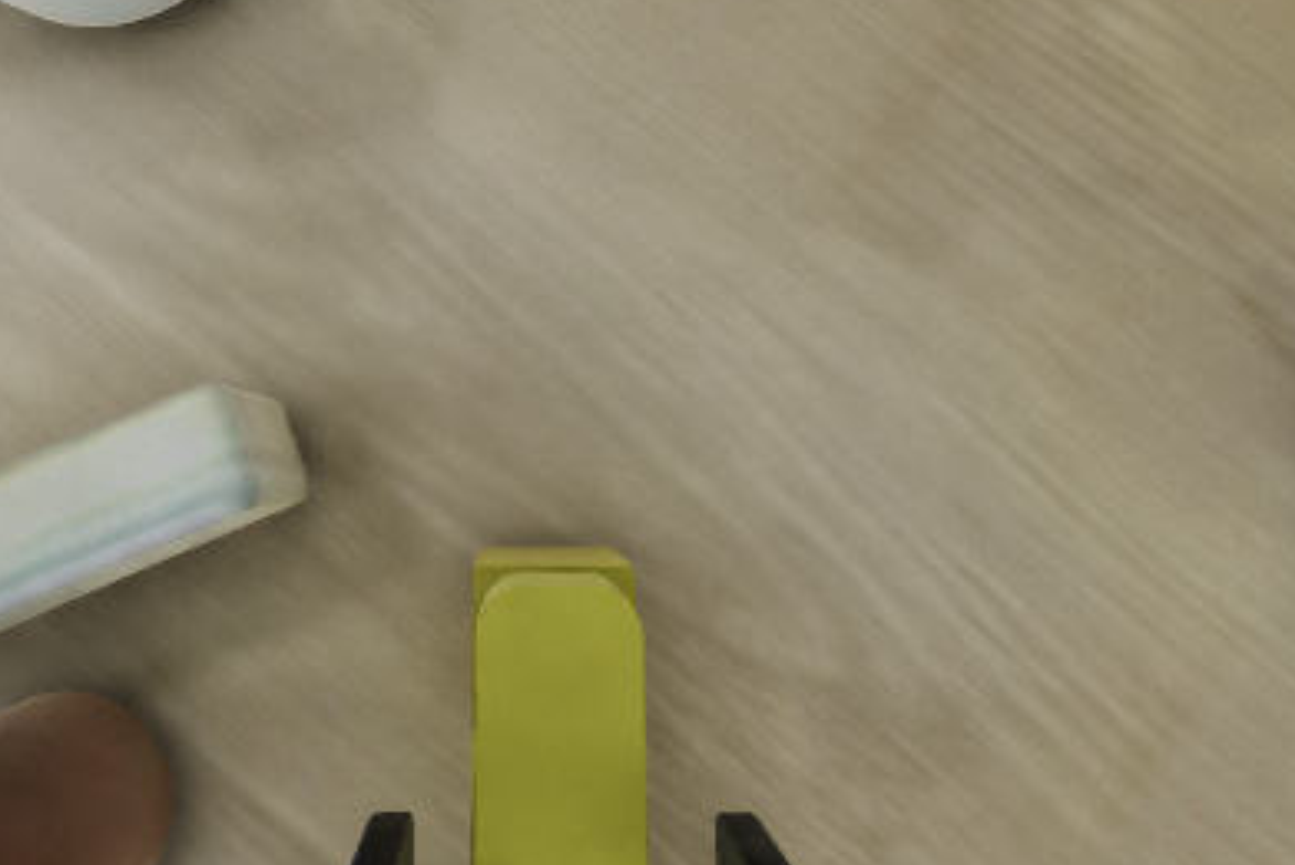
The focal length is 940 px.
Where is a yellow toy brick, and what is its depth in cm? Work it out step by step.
Location: (587, 737)
Opposite edges: (471, 830), (649, 830)
Size in the image = 649 - 471 = 178 px
True size ~ 2.9 cm
Depth = focal length * true size / size in the image = 940 * 2.9 / 178 = 15.3 cm
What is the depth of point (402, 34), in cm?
23.6
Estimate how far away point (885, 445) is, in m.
0.221
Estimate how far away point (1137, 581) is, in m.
0.217
